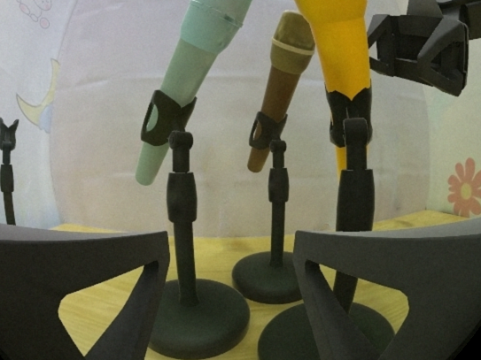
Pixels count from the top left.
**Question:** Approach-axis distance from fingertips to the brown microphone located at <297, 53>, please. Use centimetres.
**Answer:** 10.3 centimetres.

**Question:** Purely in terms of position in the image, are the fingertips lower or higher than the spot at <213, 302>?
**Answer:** Higher.

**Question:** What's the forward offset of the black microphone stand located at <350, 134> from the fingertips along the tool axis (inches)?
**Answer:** 1.0 inches.

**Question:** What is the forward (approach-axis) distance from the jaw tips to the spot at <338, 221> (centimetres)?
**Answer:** 2.6 centimetres.

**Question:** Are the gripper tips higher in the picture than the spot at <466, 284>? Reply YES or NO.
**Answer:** YES.

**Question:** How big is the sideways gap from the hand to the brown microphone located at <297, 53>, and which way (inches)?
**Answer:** Right: 2.4 inches.

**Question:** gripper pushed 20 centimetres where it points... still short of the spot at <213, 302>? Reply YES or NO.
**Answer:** NO.

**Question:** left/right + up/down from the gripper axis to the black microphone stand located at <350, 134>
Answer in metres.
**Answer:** Right: 0.065 metres and up: 0.046 metres.

